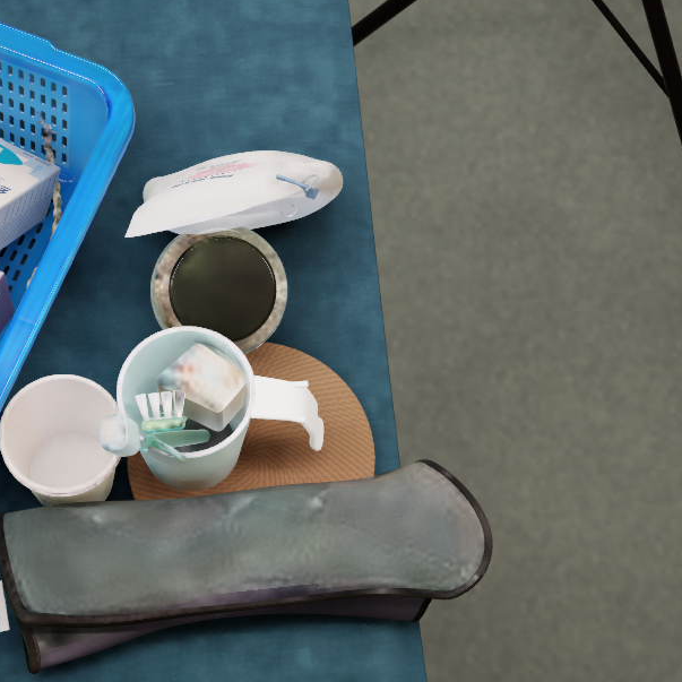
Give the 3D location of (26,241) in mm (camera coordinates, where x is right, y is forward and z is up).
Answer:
(-204, 1366, 64)

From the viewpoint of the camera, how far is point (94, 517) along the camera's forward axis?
124.2 cm

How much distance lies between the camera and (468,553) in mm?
1215

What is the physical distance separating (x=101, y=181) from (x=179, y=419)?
18.8cm

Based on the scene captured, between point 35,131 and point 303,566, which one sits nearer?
point 303,566

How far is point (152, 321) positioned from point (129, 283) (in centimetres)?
3.1

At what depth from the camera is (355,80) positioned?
1427 millimetres

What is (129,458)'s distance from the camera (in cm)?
131.5

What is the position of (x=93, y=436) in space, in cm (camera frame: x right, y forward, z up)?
(-15.4, 130.7, -5.9)

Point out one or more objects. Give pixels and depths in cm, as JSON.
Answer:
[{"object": "dark grey case", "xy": [171, 545], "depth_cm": 123.2}, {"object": "blue basket", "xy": [105, 117], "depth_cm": 129.7}, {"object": "white bag", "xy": [244, 187], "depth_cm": 123.2}, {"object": "cup", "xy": [70, 412], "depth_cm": 128.4}]

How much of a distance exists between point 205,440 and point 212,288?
0.362 feet

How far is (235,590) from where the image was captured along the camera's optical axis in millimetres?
1226

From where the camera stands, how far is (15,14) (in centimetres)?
143.0

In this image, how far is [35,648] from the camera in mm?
1229

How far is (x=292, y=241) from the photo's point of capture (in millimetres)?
1378

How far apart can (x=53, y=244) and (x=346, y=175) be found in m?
0.231

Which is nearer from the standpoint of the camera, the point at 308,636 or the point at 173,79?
the point at 308,636
